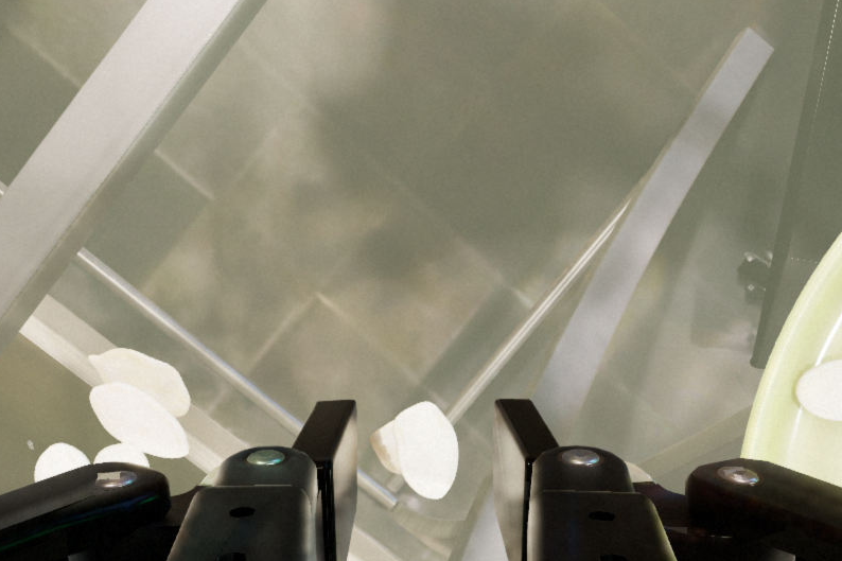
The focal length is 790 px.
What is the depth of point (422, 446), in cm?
15.2
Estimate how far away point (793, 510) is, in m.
0.09
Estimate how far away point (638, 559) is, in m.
0.06
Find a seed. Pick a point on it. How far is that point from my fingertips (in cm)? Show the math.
Where the fingertips would meet: at (425, 450), depth ≈ 14.7 cm
Seed: at (426, 430), depth ≈ 15.2 cm
Forward = object depth - fingertip depth = 15.2 - 14.7 = 0.5 cm
Right of the fingertips ≈ 0.0 cm
Down from the fingertips ≈ -0.3 cm
Distance = √(forward² + right² + down²) = √(0.5² + 0.0² + (-0.3)²) = 0.6 cm
